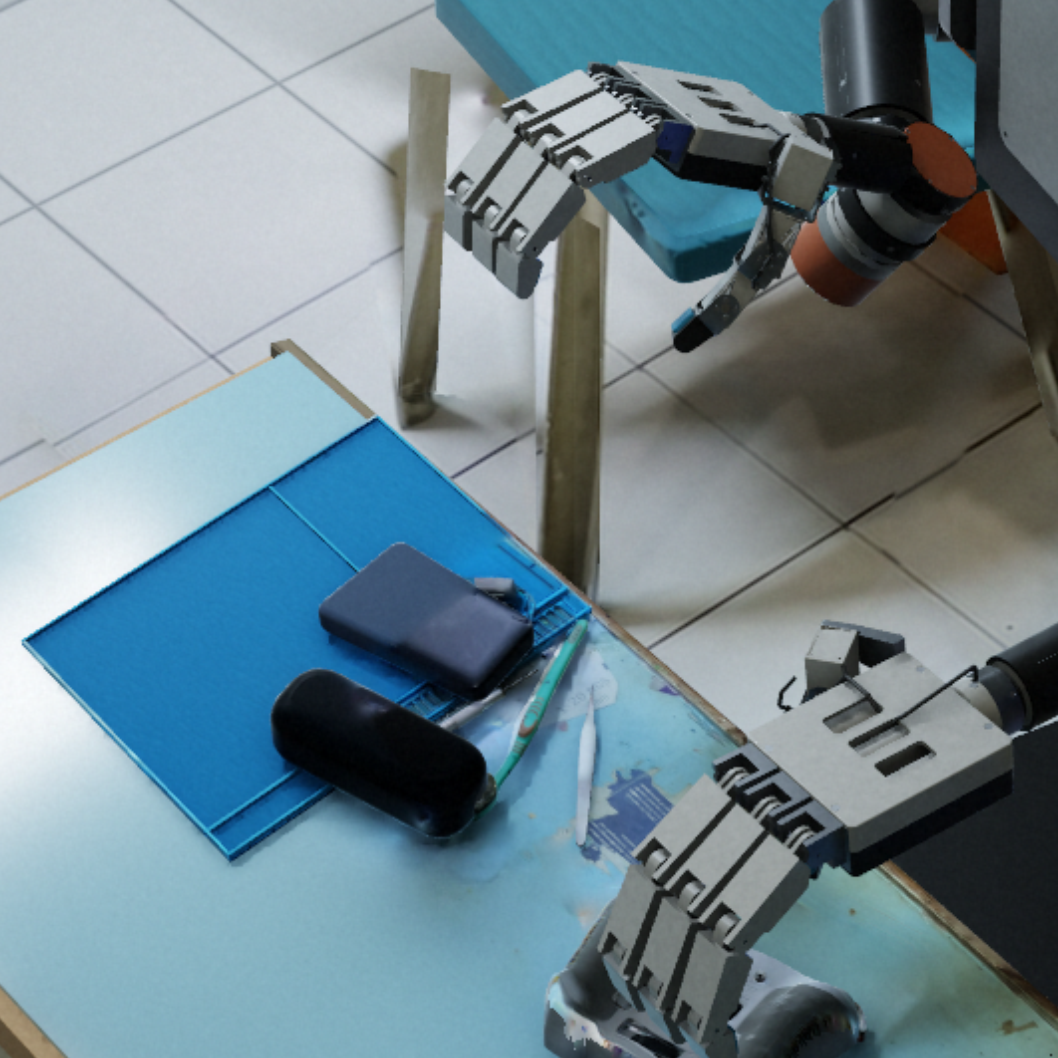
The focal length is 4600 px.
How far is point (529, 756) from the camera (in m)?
2.87
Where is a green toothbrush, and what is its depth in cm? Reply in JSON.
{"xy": [568, 644], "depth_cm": 293.1}
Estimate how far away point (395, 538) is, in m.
3.02
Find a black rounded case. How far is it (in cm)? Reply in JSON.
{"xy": [379, 752], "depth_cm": 281.4}
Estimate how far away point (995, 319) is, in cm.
450.0
